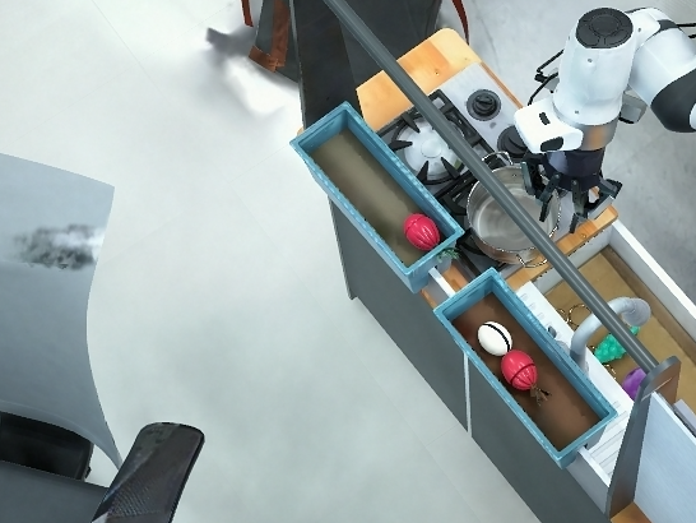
Input: Find the depth of the white toy at pixel <500, 346>. Use meters. Format: JSON
Output: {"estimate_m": 2.64}
Input: I want the one farther from the camera, the spot at <333, 279> or the blue planter box at pixel <351, 175>. Format: JSON
Output: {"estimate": "spot at <333, 279>"}
Input: The red toy vegetable at pixel <524, 375> — depth (meters)? Format: JSON
Output: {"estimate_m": 2.61}
Input: is the spot at <504, 308> closer than 6 m to the camera
Format: JSON
Output: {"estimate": true}
